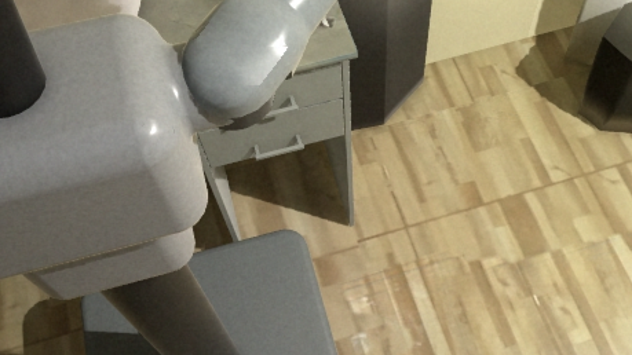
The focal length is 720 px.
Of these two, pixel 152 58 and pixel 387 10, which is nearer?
pixel 152 58

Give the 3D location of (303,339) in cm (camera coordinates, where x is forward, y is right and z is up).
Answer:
(174.7, -2.5, -38.7)

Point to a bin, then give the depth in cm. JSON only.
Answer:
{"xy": [623, 92], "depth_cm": 203.7}

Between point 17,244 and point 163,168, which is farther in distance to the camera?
point 17,244

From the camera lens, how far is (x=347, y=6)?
1.802 m

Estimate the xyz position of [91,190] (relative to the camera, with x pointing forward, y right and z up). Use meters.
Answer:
(0.752, -0.222, -0.012)

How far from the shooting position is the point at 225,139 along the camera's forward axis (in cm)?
158.8

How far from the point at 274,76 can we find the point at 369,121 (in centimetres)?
153.0

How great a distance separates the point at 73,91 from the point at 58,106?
0.021 m

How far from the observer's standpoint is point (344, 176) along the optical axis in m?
1.943

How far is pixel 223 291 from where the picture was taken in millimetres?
1818

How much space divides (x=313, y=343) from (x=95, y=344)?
0.511m

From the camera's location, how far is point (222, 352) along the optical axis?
152.9cm

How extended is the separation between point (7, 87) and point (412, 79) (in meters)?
1.711

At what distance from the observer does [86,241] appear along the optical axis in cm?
84.1

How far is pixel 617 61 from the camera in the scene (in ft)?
6.437

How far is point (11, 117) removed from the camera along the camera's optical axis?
28.87 inches

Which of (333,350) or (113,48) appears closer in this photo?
(113,48)
